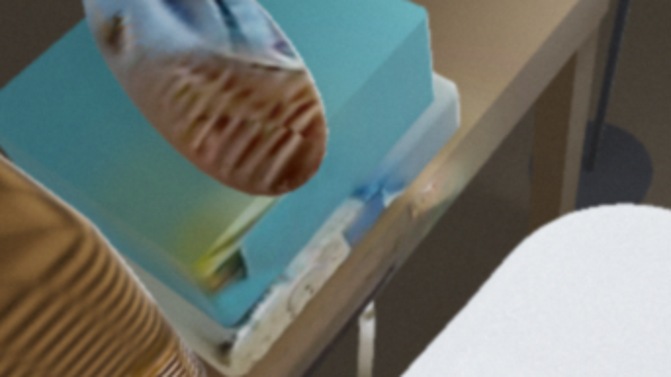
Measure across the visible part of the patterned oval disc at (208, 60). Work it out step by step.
Real size ≈ 14.7 cm
Edges: (144, 116), (264, 12)
Size in the image = sqrt((264 - 144)^2 + (116 - 12)^2) = 159 px
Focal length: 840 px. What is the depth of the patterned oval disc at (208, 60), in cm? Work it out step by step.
Depth = focal length * real size / size in the image = 840 * 14.7 / 159 = 77.7 cm
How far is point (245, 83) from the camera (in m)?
0.72
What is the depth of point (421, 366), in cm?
108.6
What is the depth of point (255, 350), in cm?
80.6
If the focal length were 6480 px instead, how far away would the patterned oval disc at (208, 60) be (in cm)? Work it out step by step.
Depth = focal length * real size / size in the image = 6480 * 14.7 / 159 = 599.1 cm
